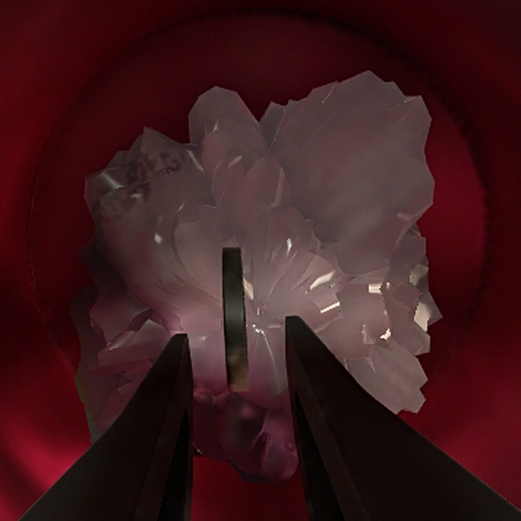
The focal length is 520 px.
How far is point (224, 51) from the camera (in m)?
0.175
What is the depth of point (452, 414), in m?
0.178
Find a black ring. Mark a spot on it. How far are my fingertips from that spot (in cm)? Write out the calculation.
Where the fingertips would meet: pixel (237, 346), depth: about 11.4 cm
Black ring: pixel (236, 267), depth: about 12.1 cm
Ahead = object depth - fingertip depth = 12.1 - 11.4 = 0.7 cm
Right of the fingertips: about 0.0 cm
Down from the fingertips: about -1.6 cm
Distance = sqrt(ahead^2 + right^2 + down^2) = sqrt(0.7^2 + 0.0^2 + (-1.6)^2) = 1.7 cm
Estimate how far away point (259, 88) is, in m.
0.177
